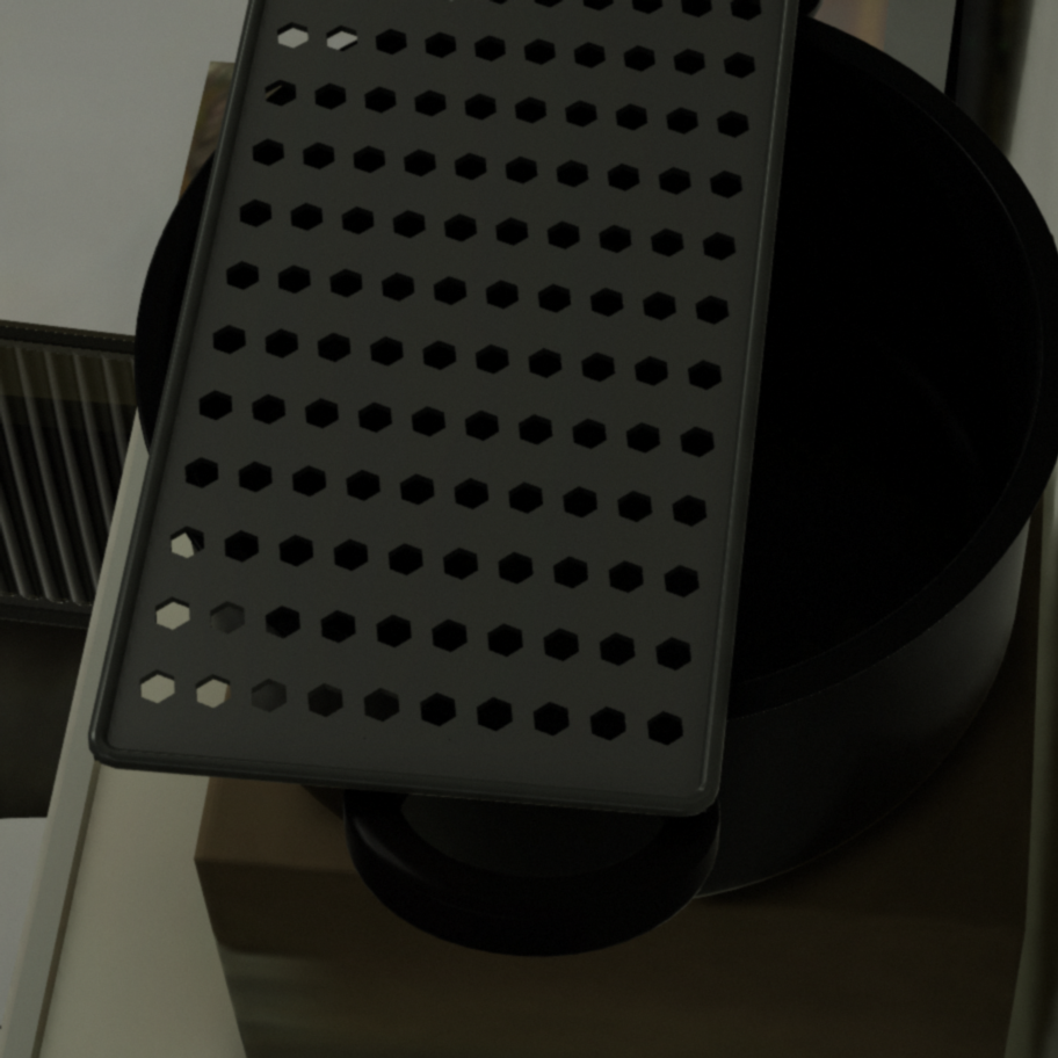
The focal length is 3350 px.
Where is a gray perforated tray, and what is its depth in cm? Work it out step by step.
Location: (704, 159)
Edges: (170, 355), (757, 414)
Size in the image = √((757 - 170)² + (414 - 355)²) = 590 px
Real size ≈ 15.8 cm
Depth = focal length × real size / size in the image = 3350 × 15.8 / 590 = 89.7 cm
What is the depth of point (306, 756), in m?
0.830
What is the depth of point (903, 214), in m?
0.987
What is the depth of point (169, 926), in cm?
110.3
